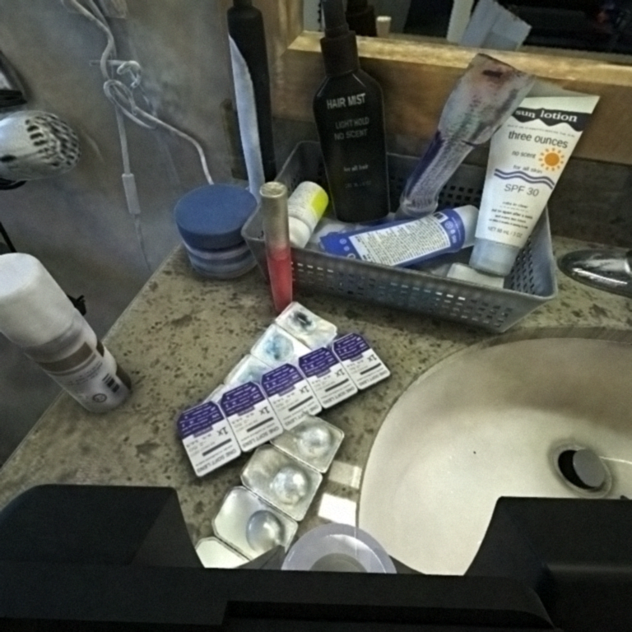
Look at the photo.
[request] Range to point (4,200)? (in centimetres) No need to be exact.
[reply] 65 cm
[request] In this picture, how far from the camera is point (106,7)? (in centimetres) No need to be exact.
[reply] 36 cm
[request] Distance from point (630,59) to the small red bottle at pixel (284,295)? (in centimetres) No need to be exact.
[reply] 31 cm
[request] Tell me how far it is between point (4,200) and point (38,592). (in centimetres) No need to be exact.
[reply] 82 cm
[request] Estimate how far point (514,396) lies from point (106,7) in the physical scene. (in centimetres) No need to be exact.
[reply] 55 cm
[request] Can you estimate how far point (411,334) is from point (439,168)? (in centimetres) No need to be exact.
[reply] 14 cm
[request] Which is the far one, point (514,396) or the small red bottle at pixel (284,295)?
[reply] point (514,396)
